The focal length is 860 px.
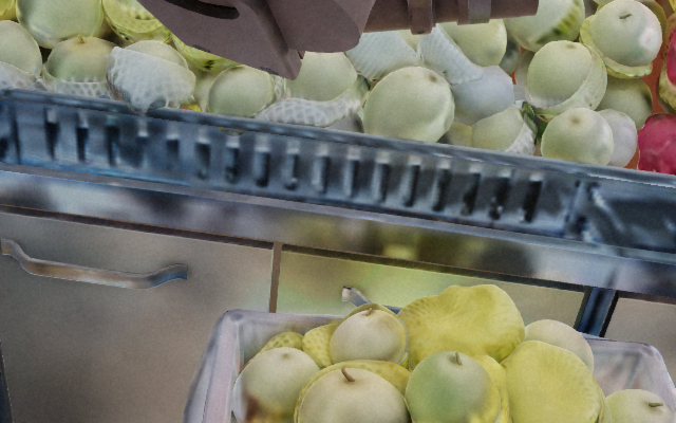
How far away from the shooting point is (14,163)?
1024 millimetres

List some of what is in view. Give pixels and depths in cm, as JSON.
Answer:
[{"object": "grey metal display rail", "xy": [594, 217], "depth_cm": 99.8}]

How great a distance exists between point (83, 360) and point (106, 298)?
0.12 m

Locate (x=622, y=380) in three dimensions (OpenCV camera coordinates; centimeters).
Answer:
(33.6, 19.9, 101.5)

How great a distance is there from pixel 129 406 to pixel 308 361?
40.7 cm

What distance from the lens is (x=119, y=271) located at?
103.9 cm

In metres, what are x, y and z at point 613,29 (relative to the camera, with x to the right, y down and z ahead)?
(0.315, -0.208, 0.985)

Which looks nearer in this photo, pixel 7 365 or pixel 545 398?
pixel 545 398

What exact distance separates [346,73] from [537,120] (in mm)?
237

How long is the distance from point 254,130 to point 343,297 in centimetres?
24.3

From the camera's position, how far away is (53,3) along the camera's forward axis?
97.6cm

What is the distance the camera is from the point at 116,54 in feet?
3.16

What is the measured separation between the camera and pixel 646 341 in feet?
3.50

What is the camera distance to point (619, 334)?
106.6 cm

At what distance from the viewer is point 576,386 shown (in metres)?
0.86

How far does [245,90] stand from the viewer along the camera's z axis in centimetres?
96.4

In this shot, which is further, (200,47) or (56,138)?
(56,138)

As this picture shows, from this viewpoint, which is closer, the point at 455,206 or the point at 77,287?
the point at 455,206
